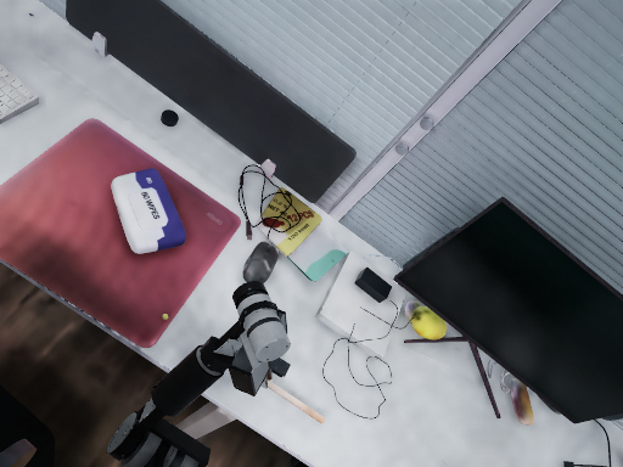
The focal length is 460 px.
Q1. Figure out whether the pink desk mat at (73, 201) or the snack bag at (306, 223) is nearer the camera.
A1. Weighing the snack bag at (306, 223) against the pink desk mat at (73, 201) for camera distance, the nearer is the pink desk mat.

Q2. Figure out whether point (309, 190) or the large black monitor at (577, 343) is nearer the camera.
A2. Weighing the large black monitor at (577, 343) against point (309, 190) for camera distance, the nearer is the large black monitor at (577, 343).

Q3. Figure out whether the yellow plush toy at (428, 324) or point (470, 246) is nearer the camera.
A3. Weighing point (470, 246) against the yellow plush toy at (428, 324) for camera distance, the nearer is point (470, 246).

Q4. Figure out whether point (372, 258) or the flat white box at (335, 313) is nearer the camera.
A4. Weighing the flat white box at (335, 313) against point (372, 258) for camera distance, the nearer is the flat white box at (335, 313).

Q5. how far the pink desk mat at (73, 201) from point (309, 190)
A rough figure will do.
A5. Measured in 3D, the distance from the pink desk mat at (73, 201) to point (309, 190) is 57 centimeters.

